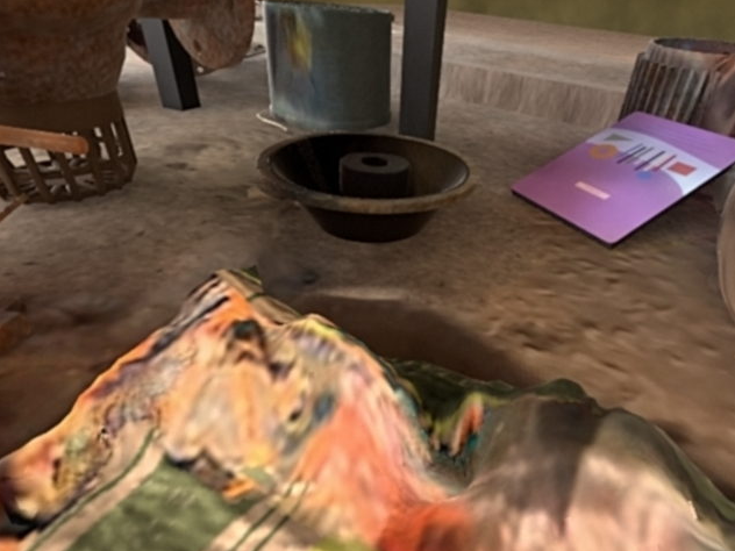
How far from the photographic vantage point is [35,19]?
1.290ft

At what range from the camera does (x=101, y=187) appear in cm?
51.0

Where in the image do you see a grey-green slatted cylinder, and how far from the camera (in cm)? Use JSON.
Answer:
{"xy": [325, 78], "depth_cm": 75.4}

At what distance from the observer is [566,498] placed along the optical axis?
0.17 metres

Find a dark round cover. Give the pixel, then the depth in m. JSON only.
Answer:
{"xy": [363, 174], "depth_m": 0.483}

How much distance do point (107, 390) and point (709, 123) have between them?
0.71m

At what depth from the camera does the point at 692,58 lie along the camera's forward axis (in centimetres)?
53.7

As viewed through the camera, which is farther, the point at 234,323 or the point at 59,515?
the point at 234,323

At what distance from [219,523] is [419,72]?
0.59 meters

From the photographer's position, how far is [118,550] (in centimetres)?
19.6

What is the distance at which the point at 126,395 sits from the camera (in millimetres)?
246

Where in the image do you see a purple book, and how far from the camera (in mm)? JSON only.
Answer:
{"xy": [613, 193], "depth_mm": 485}

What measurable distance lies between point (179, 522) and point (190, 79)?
0.82m

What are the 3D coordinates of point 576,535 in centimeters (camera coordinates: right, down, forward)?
(8.6, 10.7, 15.7)

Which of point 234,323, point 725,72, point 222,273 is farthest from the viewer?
point 725,72

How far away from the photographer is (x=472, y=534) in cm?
17.7

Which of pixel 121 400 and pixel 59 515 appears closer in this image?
pixel 59 515

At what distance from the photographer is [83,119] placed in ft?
1.56

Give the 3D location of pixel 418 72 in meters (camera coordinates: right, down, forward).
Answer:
(0.079, -0.276, 0.625)

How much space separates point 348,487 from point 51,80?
1.446ft
